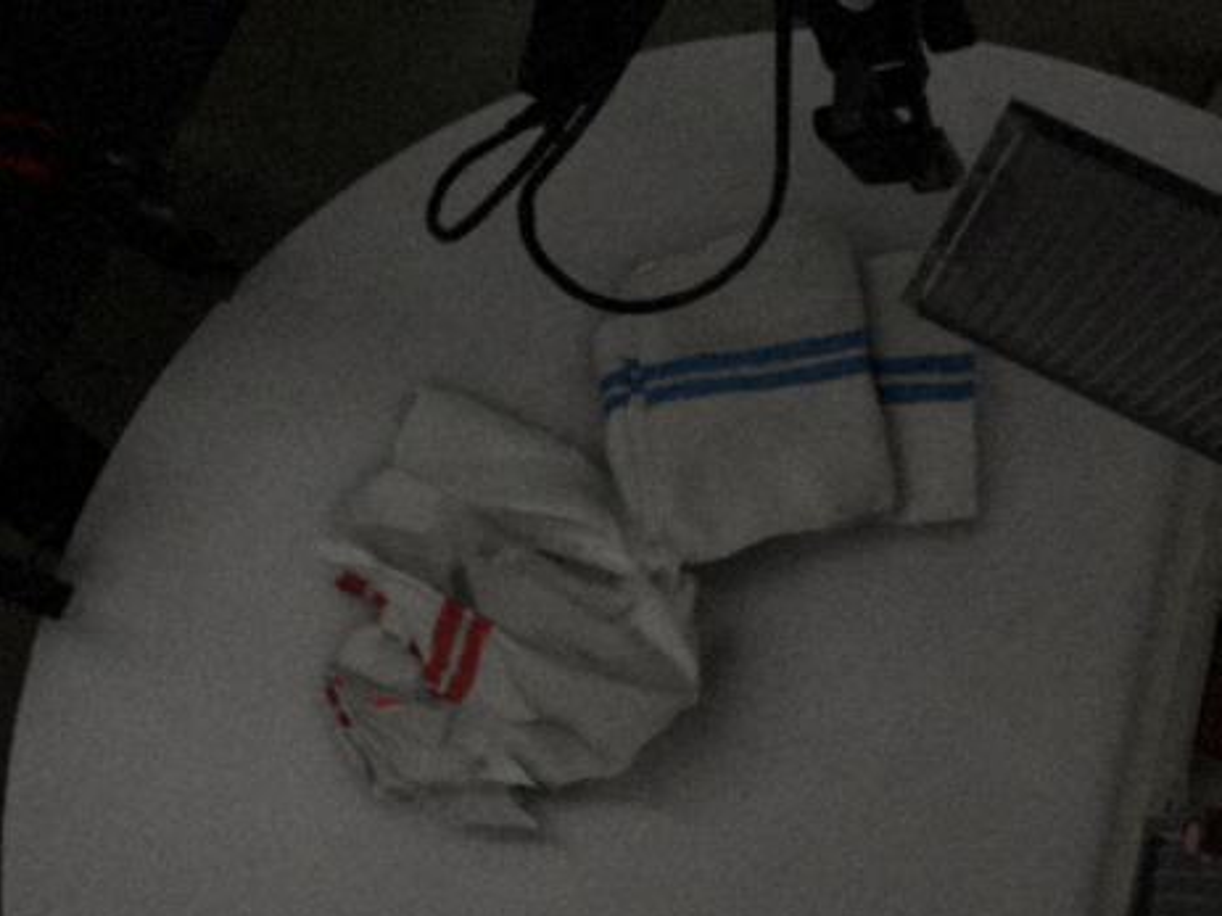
The white towel at (574, 589) has a width of 17.8 cm.
